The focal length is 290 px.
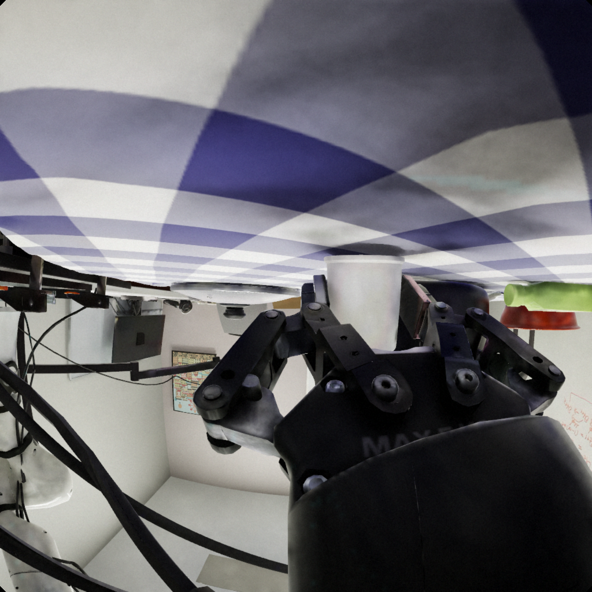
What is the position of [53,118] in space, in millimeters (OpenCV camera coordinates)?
(-45, -33, 32)

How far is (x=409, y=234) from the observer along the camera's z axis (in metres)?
0.114

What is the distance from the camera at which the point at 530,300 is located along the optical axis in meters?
0.219

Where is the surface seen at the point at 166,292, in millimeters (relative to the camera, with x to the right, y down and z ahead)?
(-637, -19, 1312)

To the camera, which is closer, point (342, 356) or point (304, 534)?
point (304, 534)

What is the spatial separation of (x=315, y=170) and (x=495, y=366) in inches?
4.30

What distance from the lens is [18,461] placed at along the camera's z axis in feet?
0.836

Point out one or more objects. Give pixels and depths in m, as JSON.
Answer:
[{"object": "green oil bottle", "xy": [552, 294], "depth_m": 0.202}, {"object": "glass lid", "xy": [237, 301], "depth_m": 0.479}, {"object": "screen", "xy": [119, 323], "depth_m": 1.698}]

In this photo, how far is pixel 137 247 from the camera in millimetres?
157

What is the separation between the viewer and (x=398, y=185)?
67mm

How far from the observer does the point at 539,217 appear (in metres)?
0.069

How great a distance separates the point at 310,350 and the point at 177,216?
0.258 feet

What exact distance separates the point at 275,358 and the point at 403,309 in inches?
3.07

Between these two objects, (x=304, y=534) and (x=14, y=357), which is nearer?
(x=304, y=534)

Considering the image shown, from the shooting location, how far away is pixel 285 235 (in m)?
0.128

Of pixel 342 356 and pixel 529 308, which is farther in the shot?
pixel 529 308

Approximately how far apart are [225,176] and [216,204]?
23 mm

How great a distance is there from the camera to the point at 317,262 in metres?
0.203
